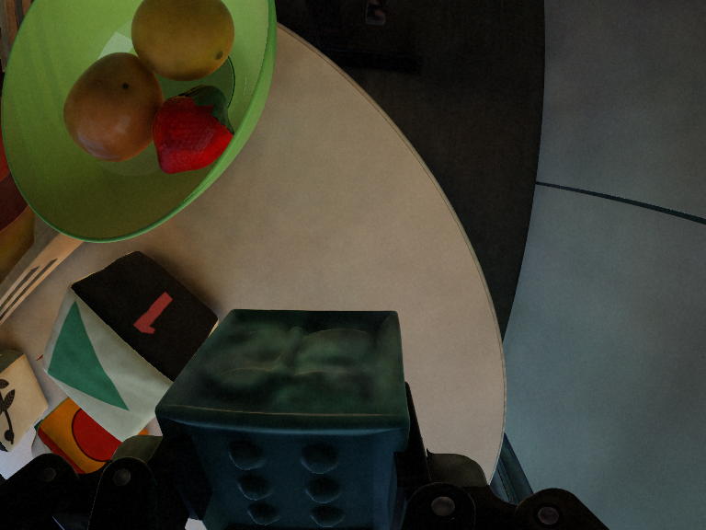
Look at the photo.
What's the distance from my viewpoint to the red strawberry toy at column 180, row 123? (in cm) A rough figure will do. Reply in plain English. Relative to the camera, the red strawberry toy at column 180, row 123 sits at a depth of 14 cm.
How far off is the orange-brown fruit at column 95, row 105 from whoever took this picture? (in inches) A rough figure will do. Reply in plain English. The orange-brown fruit at column 95, row 105 appears at a camera distance of 5 in.
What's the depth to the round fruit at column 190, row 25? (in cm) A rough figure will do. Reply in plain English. The round fruit at column 190, row 25 lies at roughly 12 cm from the camera.
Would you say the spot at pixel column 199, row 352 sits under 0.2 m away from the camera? Yes
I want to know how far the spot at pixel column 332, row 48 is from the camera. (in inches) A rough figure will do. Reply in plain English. From the lens, the spot at pixel column 332, row 48 is about 39 in away.
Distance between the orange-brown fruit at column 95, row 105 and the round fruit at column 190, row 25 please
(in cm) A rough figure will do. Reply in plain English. The orange-brown fruit at column 95, row 105 and the round fruit at column 190, row 25 are 6 cm apart.
